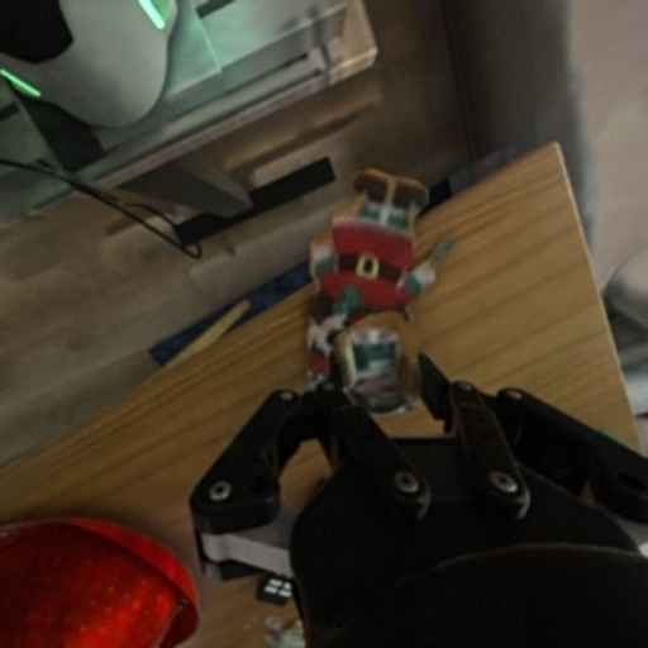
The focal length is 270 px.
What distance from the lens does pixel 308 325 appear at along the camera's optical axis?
196 mm

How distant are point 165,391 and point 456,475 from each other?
20.7 cm

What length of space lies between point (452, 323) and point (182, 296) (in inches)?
45.99

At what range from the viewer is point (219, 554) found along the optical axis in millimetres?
71

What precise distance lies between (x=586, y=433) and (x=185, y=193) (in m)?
0.70

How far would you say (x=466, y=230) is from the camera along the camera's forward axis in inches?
7.09

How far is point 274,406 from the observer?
0.354 ft

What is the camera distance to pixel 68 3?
195 millimetres

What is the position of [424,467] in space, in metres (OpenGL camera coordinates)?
(0.030, -0.043, -0.080)

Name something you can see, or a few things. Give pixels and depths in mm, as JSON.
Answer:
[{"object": "small cutout", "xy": [385, 395], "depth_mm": 173}, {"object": "patterned cutout", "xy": [373, 275], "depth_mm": 184}]

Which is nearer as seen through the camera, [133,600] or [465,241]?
[465,241]

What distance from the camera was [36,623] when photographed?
7.47 inches

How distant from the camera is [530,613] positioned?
31 millimetres

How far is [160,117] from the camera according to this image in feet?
1.11

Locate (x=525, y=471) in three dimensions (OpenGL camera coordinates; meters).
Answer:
(0.061, -0.044, -0.081)

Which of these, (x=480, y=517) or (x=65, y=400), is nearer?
(x=480, y=517)

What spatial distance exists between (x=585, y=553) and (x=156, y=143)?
49.1 cm
